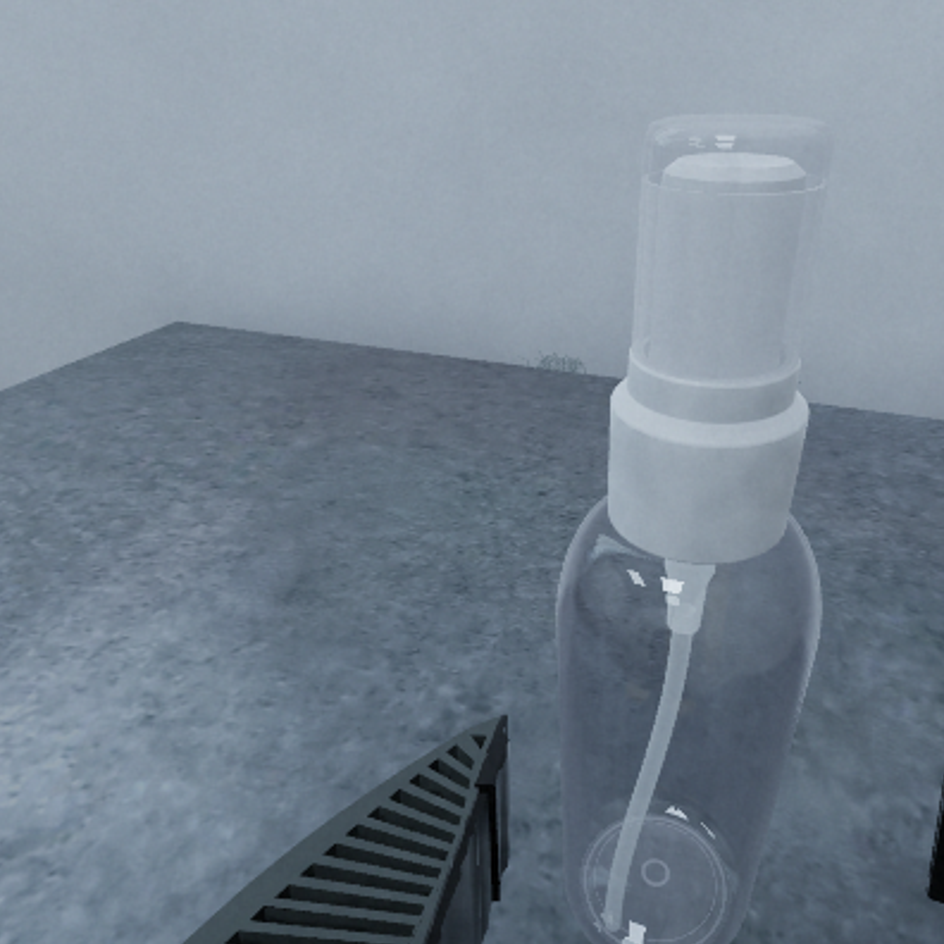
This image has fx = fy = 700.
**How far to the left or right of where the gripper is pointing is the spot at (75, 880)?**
Left 11.0 cm

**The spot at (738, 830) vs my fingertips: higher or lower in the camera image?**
Lower

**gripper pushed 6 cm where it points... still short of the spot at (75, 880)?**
No

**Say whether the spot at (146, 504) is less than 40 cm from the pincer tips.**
Yes

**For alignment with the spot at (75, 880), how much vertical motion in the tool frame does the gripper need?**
Down 5.3 cm

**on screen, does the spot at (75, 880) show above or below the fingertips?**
Below

